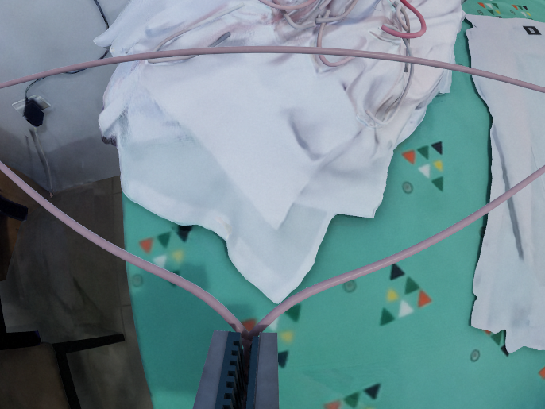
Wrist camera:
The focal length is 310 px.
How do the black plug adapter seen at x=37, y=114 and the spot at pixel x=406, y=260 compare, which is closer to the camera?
the spot at pixel x=406, y=260
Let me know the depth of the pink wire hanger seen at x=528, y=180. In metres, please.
0.114 m
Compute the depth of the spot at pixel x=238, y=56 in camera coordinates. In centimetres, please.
26.1 cm
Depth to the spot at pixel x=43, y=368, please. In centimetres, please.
61.0 cm
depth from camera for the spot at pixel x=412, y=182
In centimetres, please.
32.7 cm
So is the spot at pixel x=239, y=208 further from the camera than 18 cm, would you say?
yes
